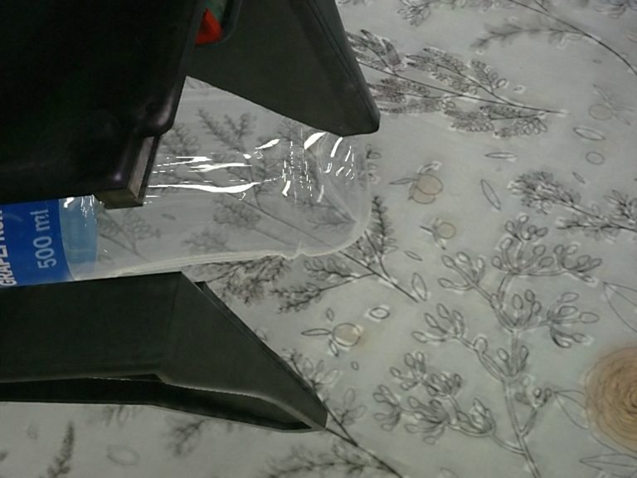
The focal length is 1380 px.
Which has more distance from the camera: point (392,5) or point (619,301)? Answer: point (392,5)
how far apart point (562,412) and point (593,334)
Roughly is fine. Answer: 3 cm
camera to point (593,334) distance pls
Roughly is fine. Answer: 45 cm
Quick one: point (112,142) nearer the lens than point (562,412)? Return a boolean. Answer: true
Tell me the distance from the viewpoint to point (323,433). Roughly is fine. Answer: 43 cm
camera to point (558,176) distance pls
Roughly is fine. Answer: 49 cm
